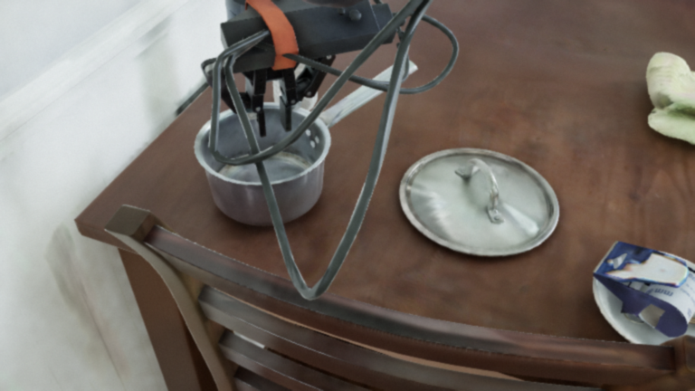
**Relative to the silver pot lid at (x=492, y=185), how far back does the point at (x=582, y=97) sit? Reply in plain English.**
Relative to the camera, the point at (x=582, y=97) is deeper than the silver pot lid at (x=492, y=185) by 22.5 centimetres.

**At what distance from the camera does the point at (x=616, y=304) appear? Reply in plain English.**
Relative to the camera, the point at (x=616, y=304) sits at a depth of 62.6 centimetres.

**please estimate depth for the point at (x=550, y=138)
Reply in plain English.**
Judging by eye, the point at (x=550, y=138) is 84.6 centimetres from the camera.

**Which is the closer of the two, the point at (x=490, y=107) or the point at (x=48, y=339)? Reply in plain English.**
Of the two, the point at (x=490, y=107) and the point at (x=48, y=339), the one nearest the camera is the point at (x=48, y=339).

